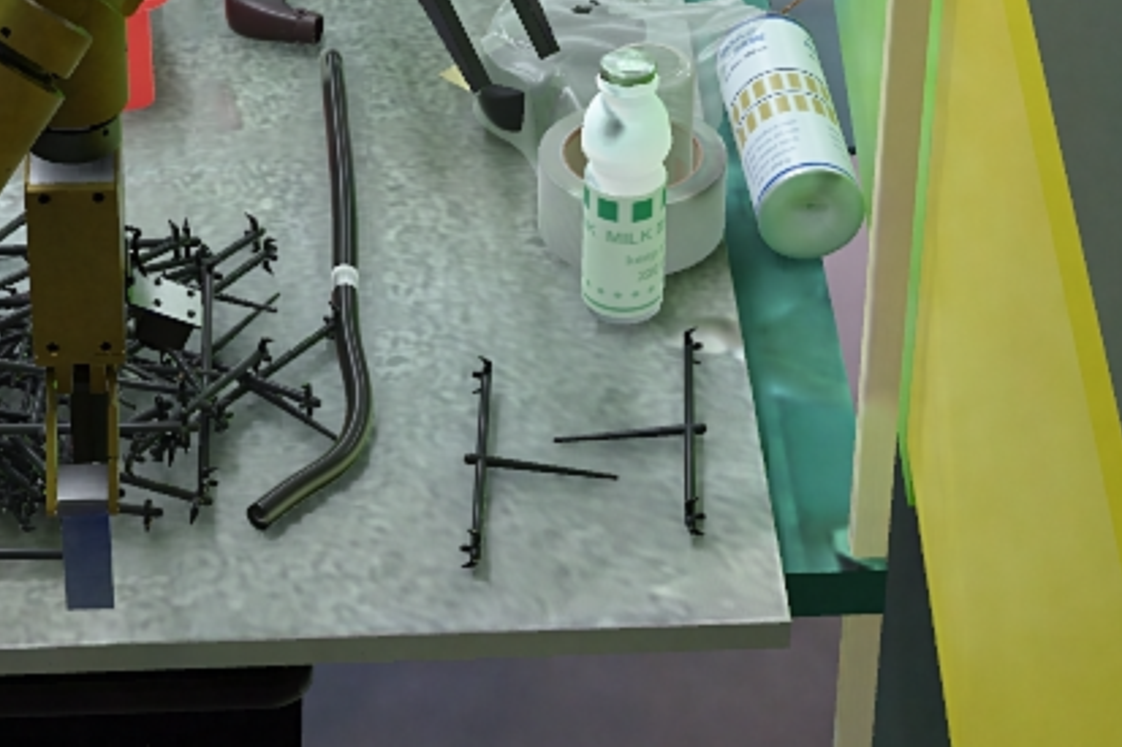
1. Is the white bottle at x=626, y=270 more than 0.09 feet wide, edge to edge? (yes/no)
Yes
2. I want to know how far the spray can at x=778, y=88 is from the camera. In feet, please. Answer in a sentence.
I'd estimate 7.0 feet.
